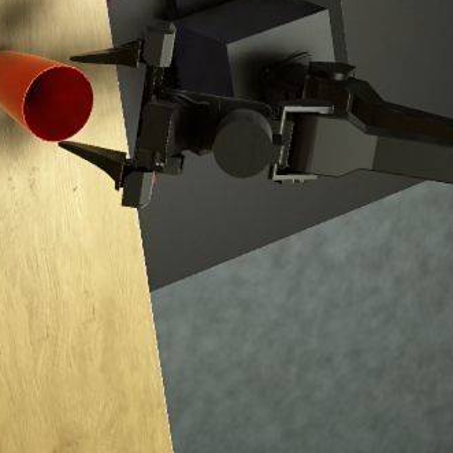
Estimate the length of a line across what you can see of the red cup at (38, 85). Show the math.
Actual span ≈ 7.4 cm
Edges: (24, 127), (47, 59)
Span in pixels = √((47 − 24)² + (127 − 59)²) = 72 px
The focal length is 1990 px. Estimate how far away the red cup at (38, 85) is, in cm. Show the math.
Distance = focal length × actual span ÷ span in pixels = 1990 × 7.4 ÷ 72 = 204.5 cm
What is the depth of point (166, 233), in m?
2.458
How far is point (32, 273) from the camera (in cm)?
219.4
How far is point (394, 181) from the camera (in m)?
2.617
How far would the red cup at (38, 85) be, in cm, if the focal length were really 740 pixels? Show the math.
Distance = focal length × actual span ÷ span in pixels = 740 × 7.4 ÷ 72 = 76.1 cm
